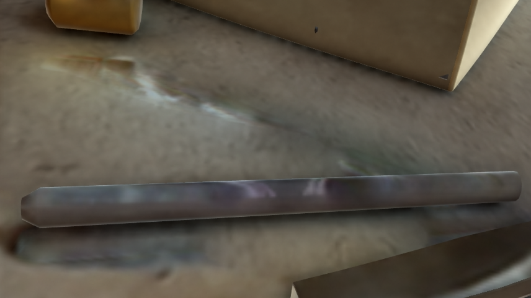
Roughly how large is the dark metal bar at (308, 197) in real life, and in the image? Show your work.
Physical size ≈ 16.3 cm
Edge pixels: (21, 208), (520, 190)
Apparent size = sqrt((520 - 21)^2 + (208 - 190)^2) = 499 px
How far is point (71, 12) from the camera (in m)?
0.315
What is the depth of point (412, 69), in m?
0.326
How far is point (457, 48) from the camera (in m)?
0.311
